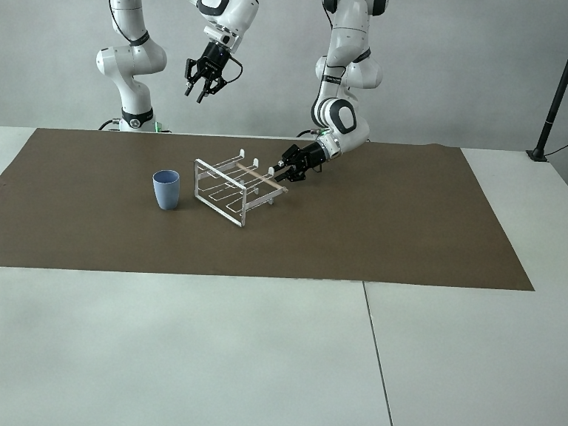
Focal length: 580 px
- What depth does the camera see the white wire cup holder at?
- 6.0 ft.
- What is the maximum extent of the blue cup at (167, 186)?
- 0.4 ft.
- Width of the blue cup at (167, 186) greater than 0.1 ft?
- Yes.
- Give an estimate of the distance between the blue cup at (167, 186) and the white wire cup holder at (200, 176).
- 0.5 ft.
